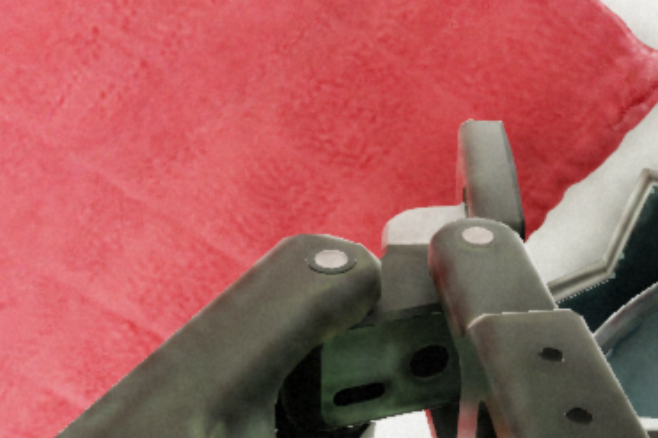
1. Does the ray from the fingers go within 5 centimetres of the surface at (132, 11)?
No
2. From this vantage point, how far off is the surface at (132, 11)? Roughly is fine. Write numbers in words.
Twenty-four centimetres
3. how far forward must the claw go to be level with the surface at (454, 39)
Roughly is fine. Write numbers in words.
Eight centimetres
4. How should I move, left or right, to get my gripper in line with the surface at (454, 39)?
Left
